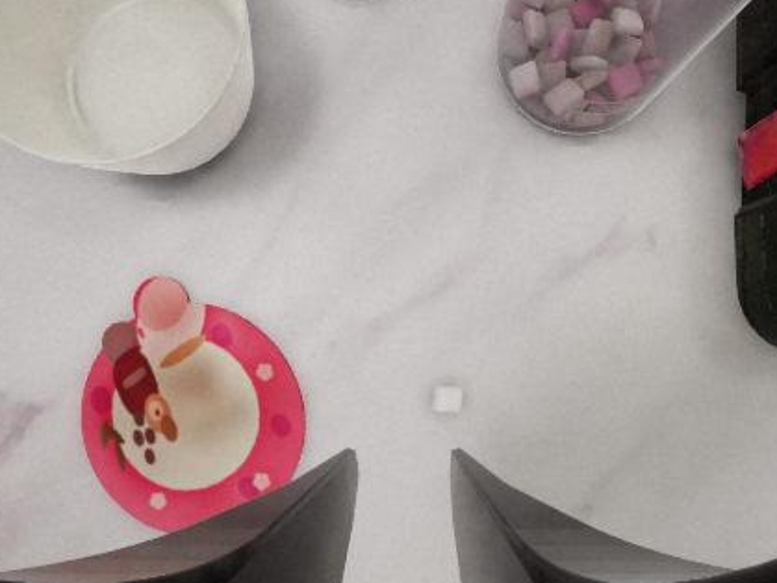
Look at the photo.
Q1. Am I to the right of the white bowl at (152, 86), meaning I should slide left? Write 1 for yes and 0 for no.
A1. 1

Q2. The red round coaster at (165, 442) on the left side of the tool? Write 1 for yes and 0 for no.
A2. 1

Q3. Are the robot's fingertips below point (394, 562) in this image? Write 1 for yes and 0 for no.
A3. 0.

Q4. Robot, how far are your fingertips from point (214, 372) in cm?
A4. About 13.8 centimetres from point (214, 372).

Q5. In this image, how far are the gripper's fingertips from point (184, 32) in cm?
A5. I'd put it at 23.4 centimetres.

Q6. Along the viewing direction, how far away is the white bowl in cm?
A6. Roughly 21.4 centimetres from the viewpoint.

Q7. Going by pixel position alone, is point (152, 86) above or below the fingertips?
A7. In the picture, point (152, 86) is above the fingertips.

